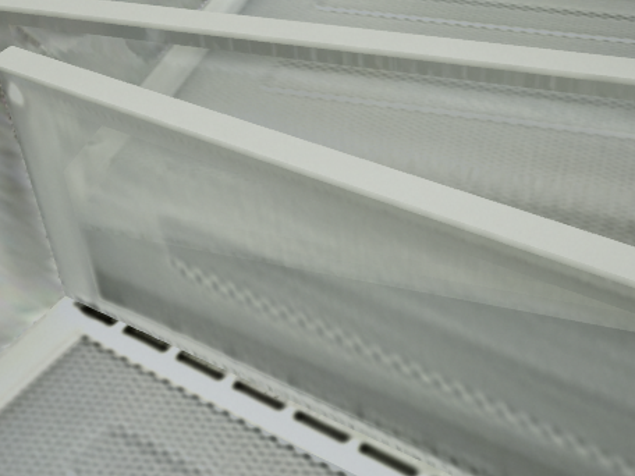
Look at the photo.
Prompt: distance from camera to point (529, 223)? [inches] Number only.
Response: 9.3

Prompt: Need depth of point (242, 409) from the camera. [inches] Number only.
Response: 13.0

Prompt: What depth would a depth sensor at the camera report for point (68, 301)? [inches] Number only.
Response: 14.7

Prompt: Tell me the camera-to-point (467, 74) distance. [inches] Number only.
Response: 12.0

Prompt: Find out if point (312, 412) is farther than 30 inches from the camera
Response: No

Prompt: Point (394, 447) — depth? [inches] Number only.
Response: 12.4

